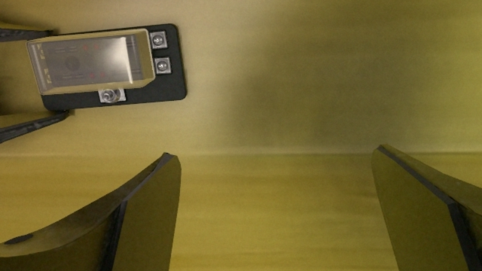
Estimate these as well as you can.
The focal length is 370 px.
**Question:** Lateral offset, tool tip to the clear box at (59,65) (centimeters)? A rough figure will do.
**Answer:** Left by 12 cm.

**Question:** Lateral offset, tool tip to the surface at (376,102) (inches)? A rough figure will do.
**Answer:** Right by 3 in.

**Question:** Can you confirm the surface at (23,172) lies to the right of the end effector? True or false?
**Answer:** False.

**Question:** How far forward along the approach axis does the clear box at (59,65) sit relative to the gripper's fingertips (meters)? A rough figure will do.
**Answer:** 0.08 m.

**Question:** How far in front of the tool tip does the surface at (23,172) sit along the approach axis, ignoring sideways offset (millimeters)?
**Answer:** 61 mm.

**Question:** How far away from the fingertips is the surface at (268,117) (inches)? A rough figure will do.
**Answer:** 5 in.

